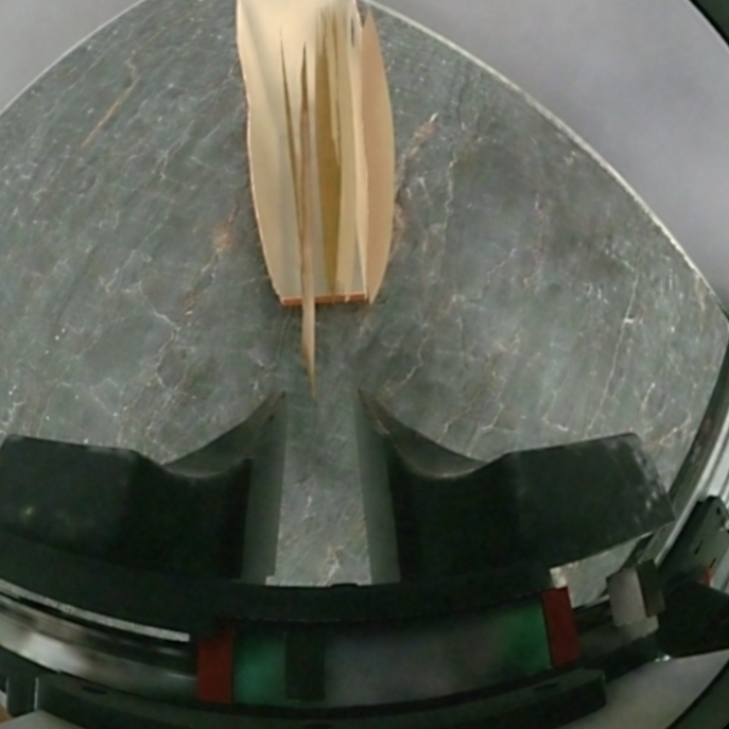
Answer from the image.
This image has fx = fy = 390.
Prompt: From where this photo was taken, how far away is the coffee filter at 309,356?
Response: 13.4 cm

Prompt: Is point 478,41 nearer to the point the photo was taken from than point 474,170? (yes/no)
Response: no

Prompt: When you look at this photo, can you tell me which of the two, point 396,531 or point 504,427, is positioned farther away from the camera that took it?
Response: point 504,427

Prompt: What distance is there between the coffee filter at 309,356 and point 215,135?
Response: 20.7 cm

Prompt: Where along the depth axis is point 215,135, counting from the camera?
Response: 23.0 cm

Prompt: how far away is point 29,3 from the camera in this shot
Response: 14.9 cm

